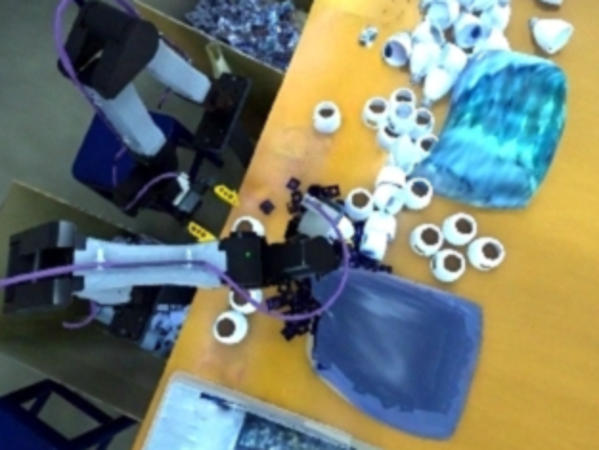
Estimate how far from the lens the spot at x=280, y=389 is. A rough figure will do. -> 31 inches
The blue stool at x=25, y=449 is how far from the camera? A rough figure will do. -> 43 inches
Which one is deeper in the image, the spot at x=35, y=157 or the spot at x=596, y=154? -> the spot at x=35, y=157
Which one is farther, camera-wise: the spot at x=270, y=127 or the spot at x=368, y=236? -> the spot at x=270, y=127
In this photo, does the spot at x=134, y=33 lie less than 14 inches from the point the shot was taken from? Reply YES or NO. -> NO
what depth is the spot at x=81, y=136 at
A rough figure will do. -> 71 inches
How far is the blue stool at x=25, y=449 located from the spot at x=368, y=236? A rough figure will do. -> 43 inches
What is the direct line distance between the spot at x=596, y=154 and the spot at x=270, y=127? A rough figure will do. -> 30 inches
